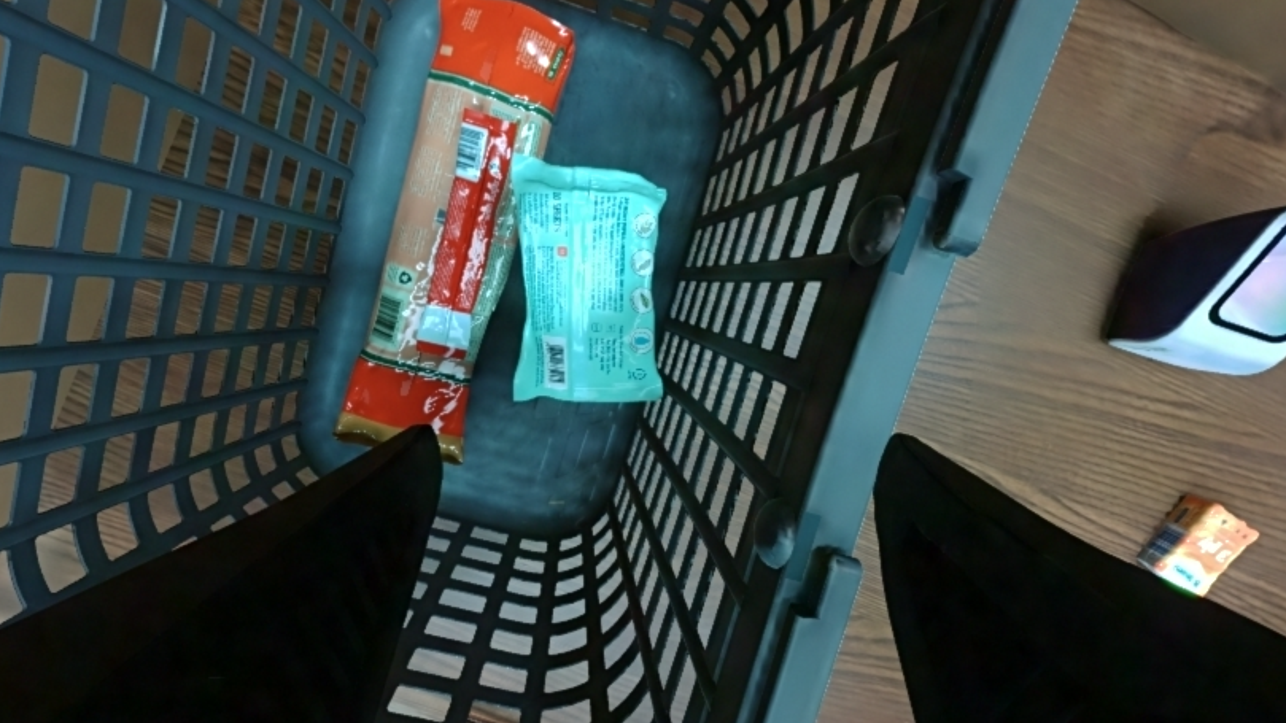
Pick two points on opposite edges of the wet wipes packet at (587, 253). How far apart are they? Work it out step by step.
Actual size: about 12.2 cm
Edges: (585, 400), (589, 167)
Size in pixels = sqrt((589 - 585)^2 + (400 - 167)^2) = 233 px
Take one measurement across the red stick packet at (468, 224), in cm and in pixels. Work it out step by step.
Actual size: about 15.2 cm
Edges: (441, 355), (491, 116)
Size in pixels = sqrt((491 - 441)^2 + (355 - 116)^2) = 244 px
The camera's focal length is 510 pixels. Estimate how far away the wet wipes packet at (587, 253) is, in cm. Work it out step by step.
Depth = focal length * actual size / size in pixels = 510 * 12.2 / 233 = 26.7 cm
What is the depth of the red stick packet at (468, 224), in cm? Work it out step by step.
Depth = focal length * actual size / size in pixels = 510 * 15.2 / 244 = 31.8 cm
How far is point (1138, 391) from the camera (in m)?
0.437
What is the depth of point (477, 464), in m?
0.381
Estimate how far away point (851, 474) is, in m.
0.139
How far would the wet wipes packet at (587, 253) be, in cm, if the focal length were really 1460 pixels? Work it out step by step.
Depth = focal length * actual size / size in pixels = 1460 * 12.2 / 233 = 76.4 cm
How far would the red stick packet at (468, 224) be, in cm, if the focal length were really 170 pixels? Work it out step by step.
Depth = focal length * actual size / size in pixels = 170 * 15.2 / 244 = 10.6 cm
